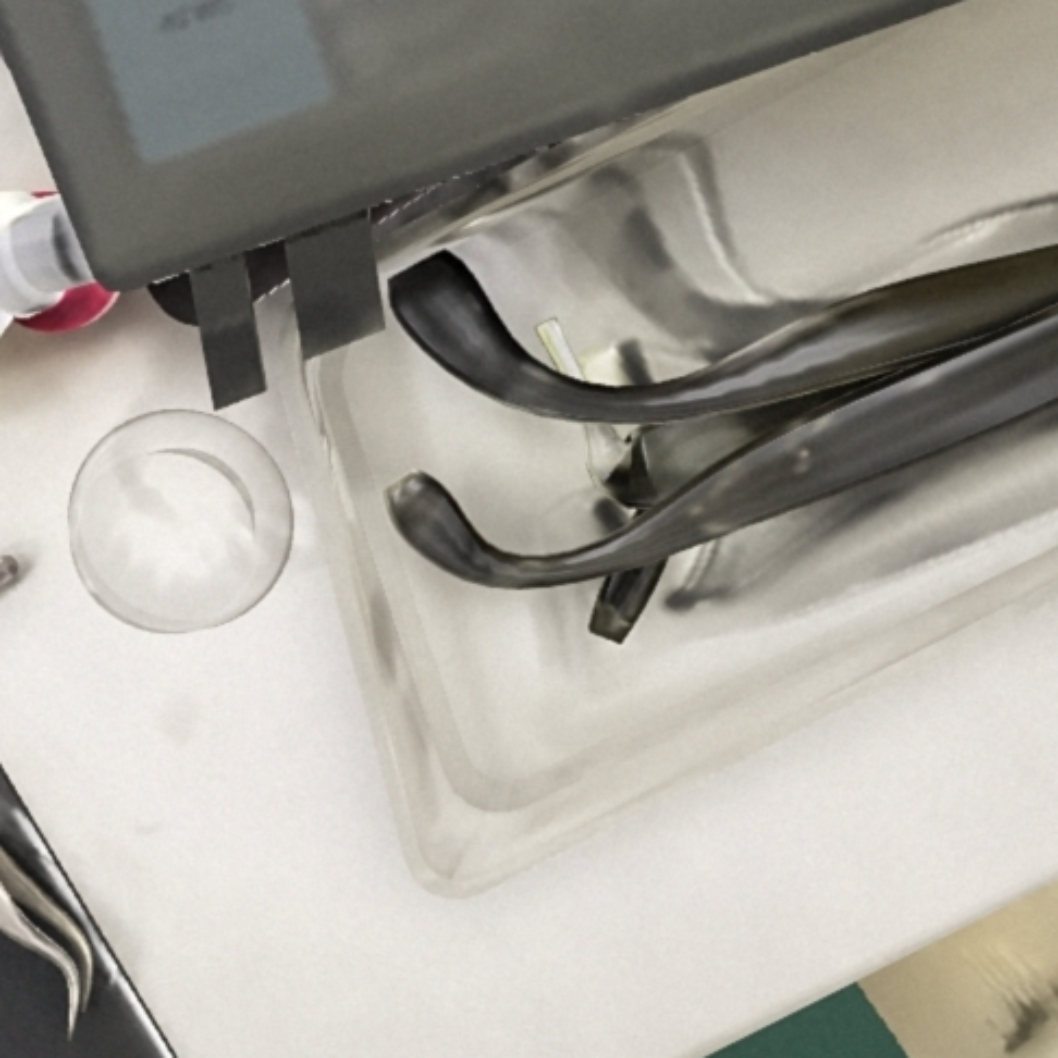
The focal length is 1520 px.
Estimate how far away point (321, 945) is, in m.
0.274
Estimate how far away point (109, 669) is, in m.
0.265
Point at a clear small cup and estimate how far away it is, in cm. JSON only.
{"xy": [205, 543], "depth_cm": 25.6}
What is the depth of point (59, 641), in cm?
26.4
